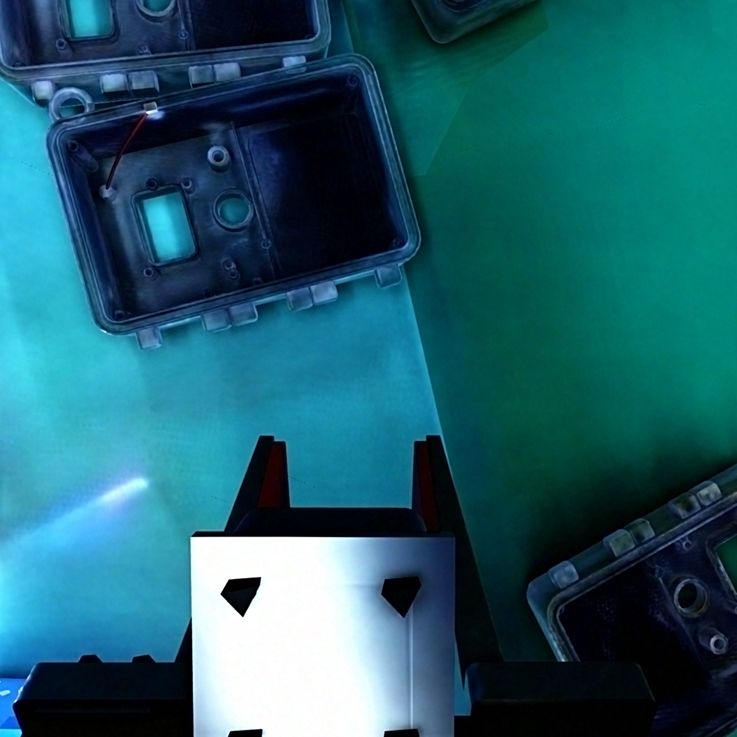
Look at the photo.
Q1. The surface at <539, 615> and the surface at <331, 709>: which of them is farther from the lens?
A1. the surface at <539, 615>

Q2. Estimate the distance between the camera and the surface at <369, 165>. [m] Roughly is fine.
A2. ~0.30m

Q3. What's the camera depth reading for the surface at <322, 524> (m)? Roughly is fine.
A3. ~0.08m

